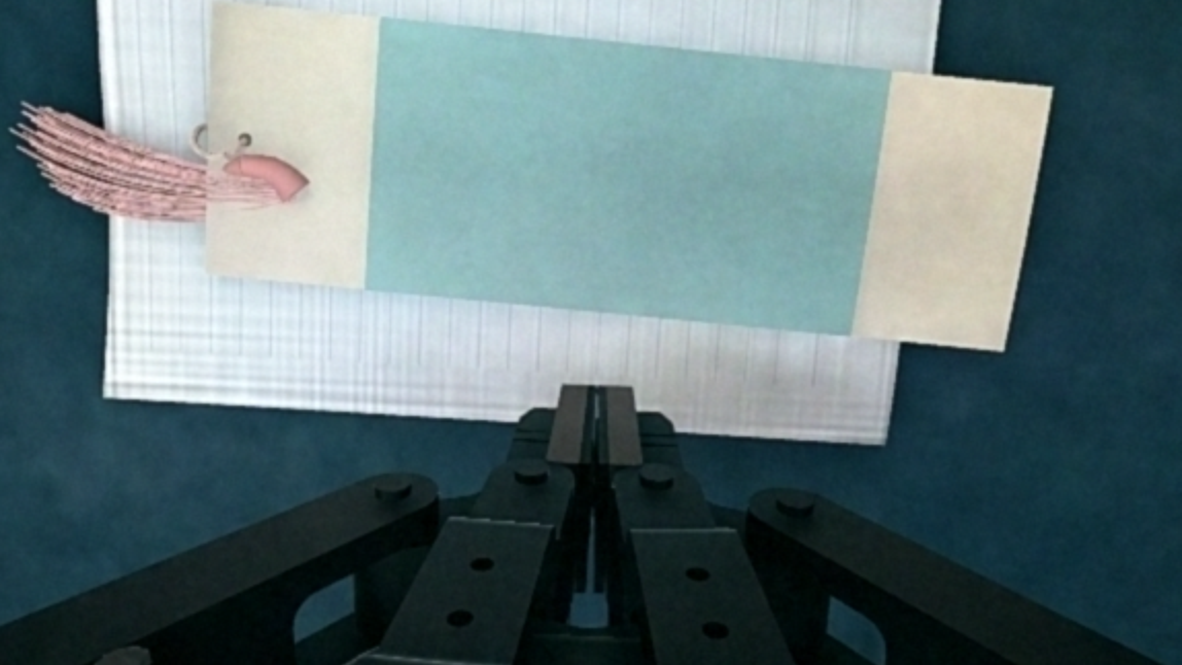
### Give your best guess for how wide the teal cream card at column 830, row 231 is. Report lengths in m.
Around 0.069 metres

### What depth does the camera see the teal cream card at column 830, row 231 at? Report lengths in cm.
Around 21.4 centimetres

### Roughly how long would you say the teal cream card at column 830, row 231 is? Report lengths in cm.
Around 25.7 centimetres

